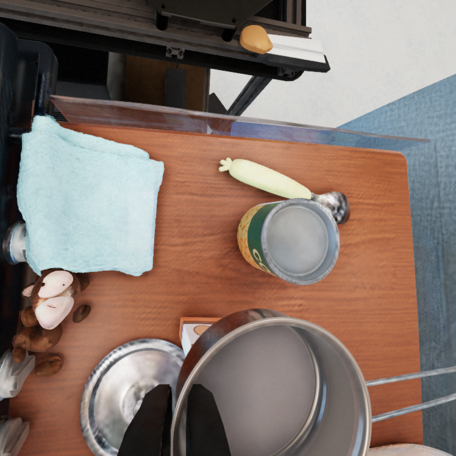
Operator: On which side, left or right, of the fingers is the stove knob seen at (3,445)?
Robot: The stove knob seen at (3,445)? left.
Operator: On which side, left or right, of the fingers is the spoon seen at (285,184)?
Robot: The spoon seen at (285,184)? right.
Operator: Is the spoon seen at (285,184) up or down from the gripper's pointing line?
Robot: To aim directly at the spoon seen at (285,184), the end effector must shift, in its own frame, up.
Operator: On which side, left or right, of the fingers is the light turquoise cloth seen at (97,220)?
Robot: The light turquoise cloth seen at (97,220)? left.
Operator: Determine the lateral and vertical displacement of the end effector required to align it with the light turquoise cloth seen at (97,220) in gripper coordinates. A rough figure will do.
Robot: Move 3 in to the left and 4 in up.
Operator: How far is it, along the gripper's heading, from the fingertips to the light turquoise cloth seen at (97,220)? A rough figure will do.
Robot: 3 in in the pointing direction.
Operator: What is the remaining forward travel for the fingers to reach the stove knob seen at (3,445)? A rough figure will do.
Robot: Still 2 in.
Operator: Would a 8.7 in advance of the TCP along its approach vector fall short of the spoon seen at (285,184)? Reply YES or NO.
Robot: NO
